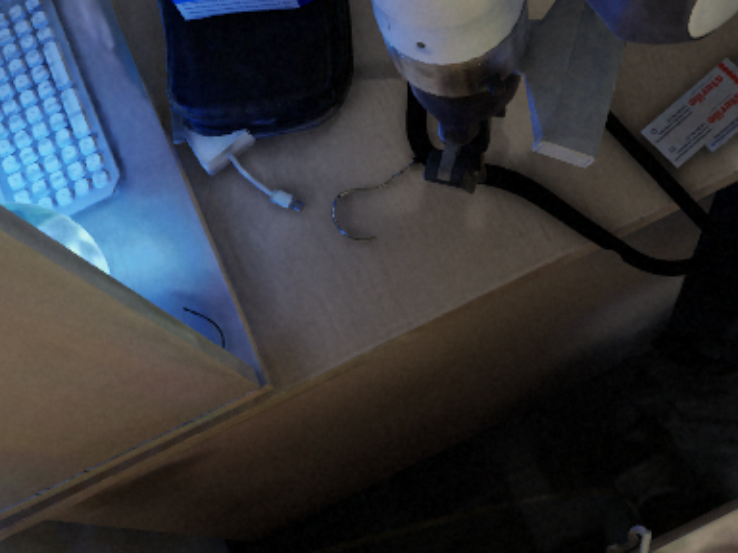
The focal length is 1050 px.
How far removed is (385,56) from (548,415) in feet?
2.561

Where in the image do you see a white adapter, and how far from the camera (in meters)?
(221, 148), 0.877 meters

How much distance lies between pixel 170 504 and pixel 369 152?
46.2 centimetres

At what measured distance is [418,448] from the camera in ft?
4.726

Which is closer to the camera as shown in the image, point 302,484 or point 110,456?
point 110,456

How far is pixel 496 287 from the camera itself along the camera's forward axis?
82.9 cm

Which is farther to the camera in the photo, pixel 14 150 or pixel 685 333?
pixel 685 333

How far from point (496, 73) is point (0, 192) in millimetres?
486

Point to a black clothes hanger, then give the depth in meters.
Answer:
(565, 210), 0.828 meters

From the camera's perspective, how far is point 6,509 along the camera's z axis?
835mm

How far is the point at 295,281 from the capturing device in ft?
2.829

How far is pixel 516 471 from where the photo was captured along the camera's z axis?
1.516m

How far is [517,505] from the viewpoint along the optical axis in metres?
1.495

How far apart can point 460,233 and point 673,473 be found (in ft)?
2.366

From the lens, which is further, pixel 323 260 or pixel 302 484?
pixel 302 484

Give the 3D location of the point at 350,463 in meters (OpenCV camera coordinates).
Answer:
(-0.023, 0.238, 1.333)

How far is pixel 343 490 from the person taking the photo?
148.9 cm

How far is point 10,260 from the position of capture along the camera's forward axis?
483 millimetres

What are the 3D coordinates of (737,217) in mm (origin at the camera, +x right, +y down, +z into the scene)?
(487, -78, 1372)

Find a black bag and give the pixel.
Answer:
[279,81]
